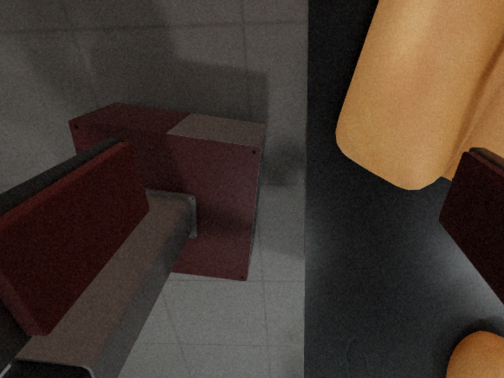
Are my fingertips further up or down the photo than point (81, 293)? In the photo, the fingertips appear further up.
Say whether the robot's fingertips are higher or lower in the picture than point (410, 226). The robot's fingertips are higher in the picture.
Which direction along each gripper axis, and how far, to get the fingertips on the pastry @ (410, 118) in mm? 57 mm to the right, 1 mm up and 71 mm forward, gripper frame.
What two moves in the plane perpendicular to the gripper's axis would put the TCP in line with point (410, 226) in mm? 96 mm to the right and 95 mm down to line up with point (410, 226).
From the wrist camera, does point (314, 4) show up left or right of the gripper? My answer: right.
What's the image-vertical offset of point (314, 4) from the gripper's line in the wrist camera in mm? 49 mm up relative to the gripper axis.
